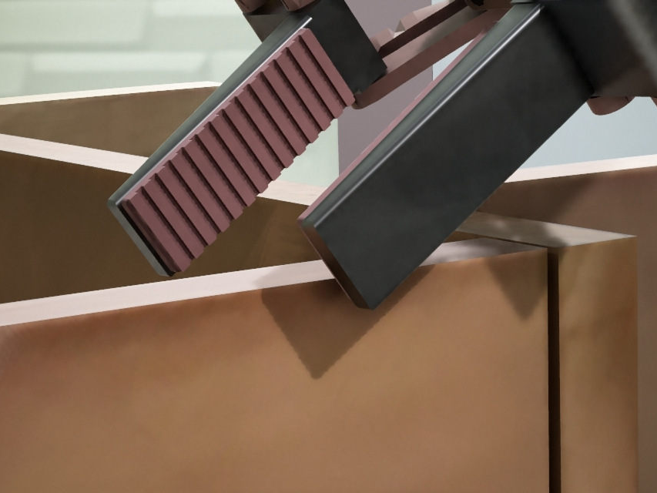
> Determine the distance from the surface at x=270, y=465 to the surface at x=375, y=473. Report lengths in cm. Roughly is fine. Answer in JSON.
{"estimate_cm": 2}
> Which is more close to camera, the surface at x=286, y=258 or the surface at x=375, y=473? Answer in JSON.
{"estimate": "surface at x=375, y=473"}
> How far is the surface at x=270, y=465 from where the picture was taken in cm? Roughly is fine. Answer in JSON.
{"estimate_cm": 35}
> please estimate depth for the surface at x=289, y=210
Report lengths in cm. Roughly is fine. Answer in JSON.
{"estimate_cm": 46}
